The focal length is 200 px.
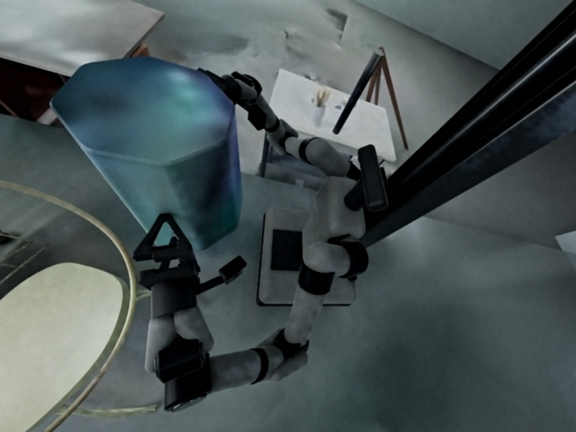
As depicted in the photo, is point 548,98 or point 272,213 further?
point 272,213

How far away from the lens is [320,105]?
1127 millimetres

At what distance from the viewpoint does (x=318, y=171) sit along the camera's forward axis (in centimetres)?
135.6

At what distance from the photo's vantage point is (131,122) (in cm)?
26.5

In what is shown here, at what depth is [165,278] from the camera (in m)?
0.31

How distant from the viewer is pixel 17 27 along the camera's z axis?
40.50 inches

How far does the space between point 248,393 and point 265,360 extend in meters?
0.63

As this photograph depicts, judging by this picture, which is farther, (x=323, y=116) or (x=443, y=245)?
(x=443, y=245)

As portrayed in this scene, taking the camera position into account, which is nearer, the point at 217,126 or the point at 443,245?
the point at 217,126

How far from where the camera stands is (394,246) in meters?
1.36

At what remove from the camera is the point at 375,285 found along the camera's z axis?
3.952 ft

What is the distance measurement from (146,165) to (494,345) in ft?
6.49

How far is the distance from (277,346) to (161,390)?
2.161 ft

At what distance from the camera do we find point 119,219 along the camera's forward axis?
43.90 inches

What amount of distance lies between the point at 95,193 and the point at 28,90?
2.429 feet

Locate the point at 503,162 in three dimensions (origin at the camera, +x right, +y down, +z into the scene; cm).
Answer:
(40.4, -10.1, 33.3)

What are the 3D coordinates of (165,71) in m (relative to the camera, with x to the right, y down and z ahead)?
(-0.170, -0.209, 0.314)
